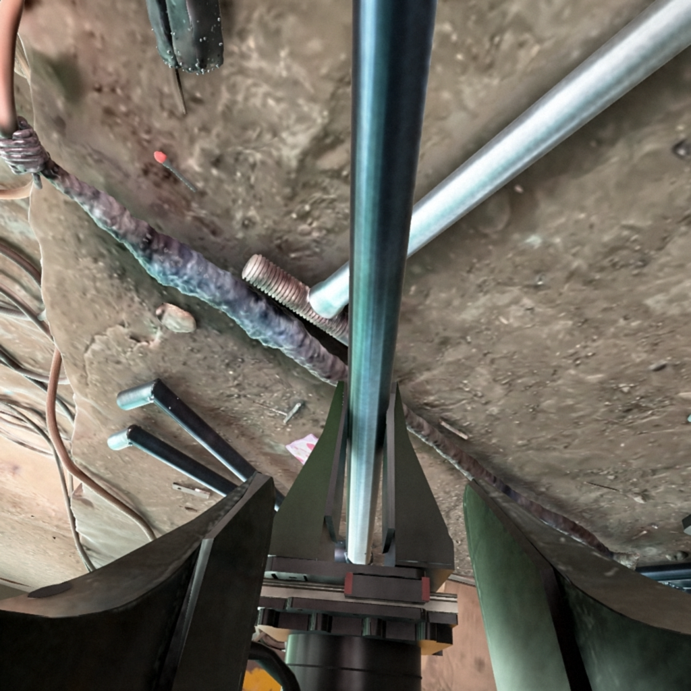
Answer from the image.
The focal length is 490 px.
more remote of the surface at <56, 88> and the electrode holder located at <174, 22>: The surface at <56, 88>
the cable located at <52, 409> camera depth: 63.6 cm
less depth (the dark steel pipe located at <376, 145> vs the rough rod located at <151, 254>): The dark steel pipe
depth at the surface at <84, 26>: 25.0 cm
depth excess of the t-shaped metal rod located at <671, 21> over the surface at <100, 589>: 10.9 cm
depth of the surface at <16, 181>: 55.5 cm
